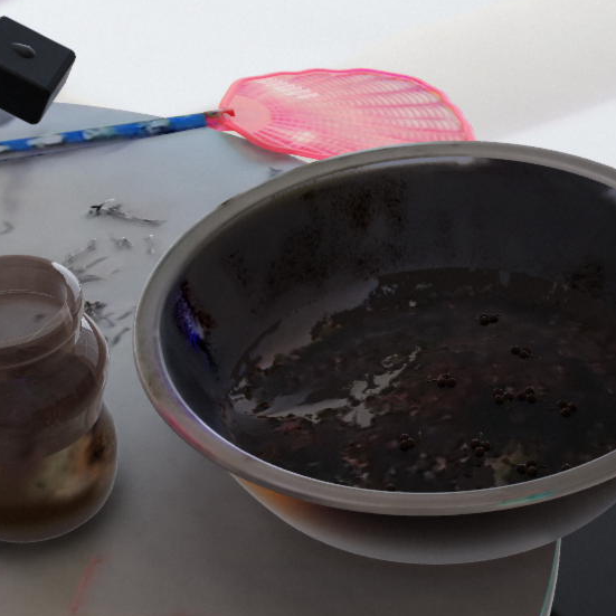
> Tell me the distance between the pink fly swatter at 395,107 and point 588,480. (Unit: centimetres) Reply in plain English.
I get 46.1 centimetres.
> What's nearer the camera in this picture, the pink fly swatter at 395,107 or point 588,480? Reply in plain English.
Point 588,480, it seems.
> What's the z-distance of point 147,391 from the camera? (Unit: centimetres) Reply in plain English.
100.0 centimetres from the camera.
